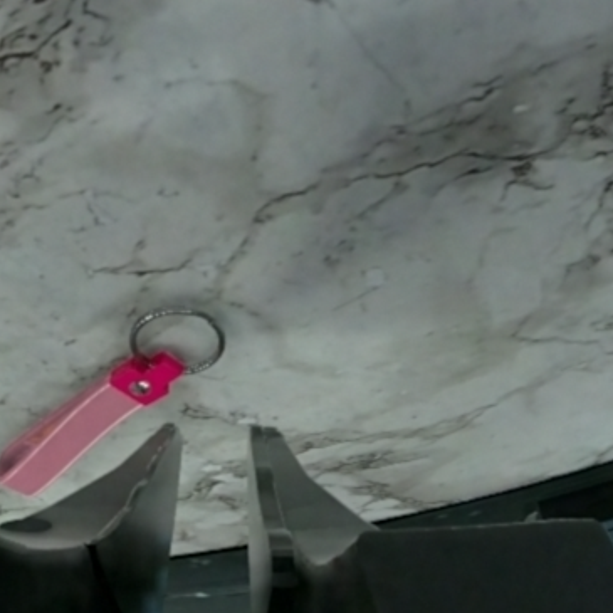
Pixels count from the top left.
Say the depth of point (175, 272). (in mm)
Roughly 160 mm from the viewpoint.
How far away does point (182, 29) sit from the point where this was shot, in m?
Roughly 0.113 m.
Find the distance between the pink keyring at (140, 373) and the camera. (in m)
0.177 m, roughly.
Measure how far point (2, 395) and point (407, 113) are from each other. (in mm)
It's about 167 mm.
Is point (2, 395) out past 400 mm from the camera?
nope
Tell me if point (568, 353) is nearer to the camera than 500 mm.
yep
